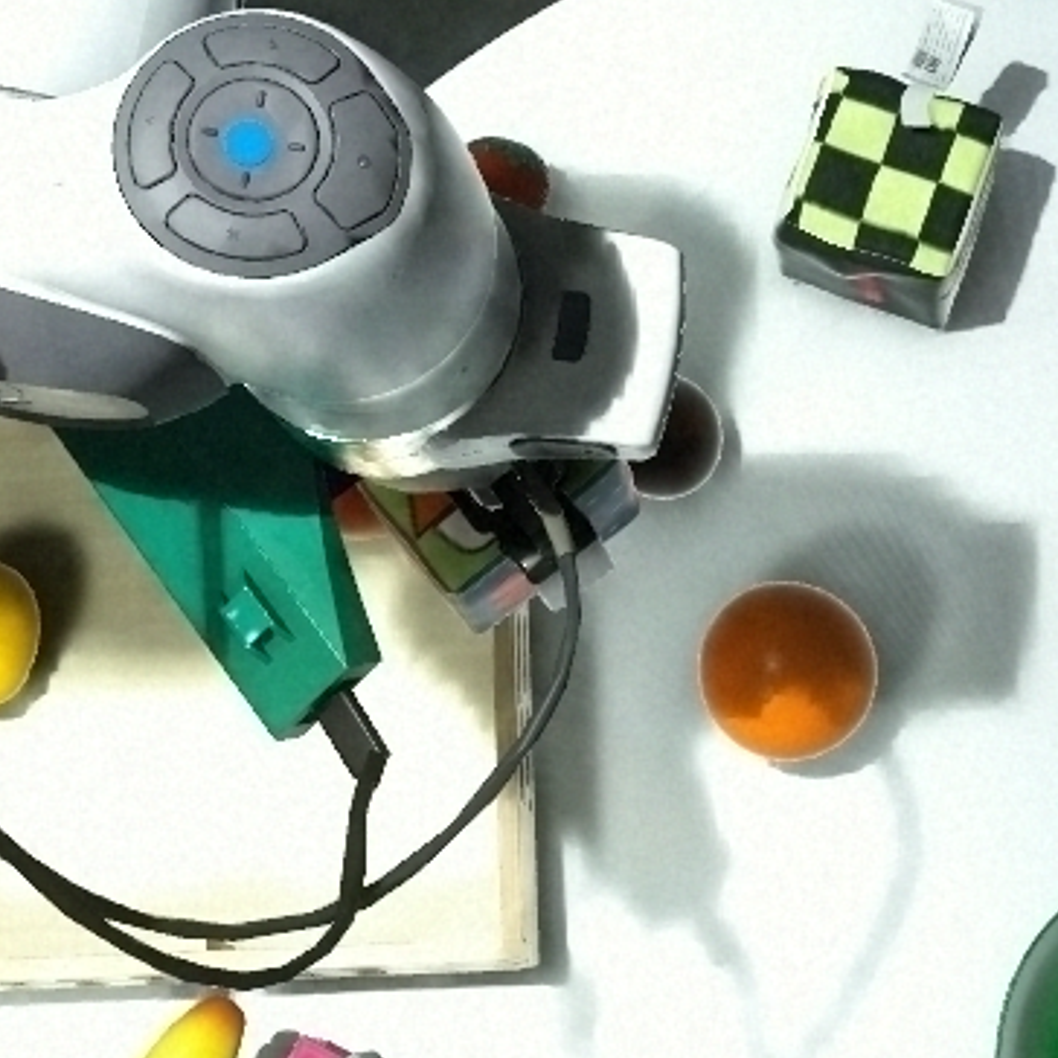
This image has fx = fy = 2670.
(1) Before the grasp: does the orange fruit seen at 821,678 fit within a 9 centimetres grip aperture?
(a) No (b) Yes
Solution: b
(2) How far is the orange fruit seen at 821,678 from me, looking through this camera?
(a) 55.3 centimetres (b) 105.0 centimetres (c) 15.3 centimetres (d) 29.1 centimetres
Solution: b
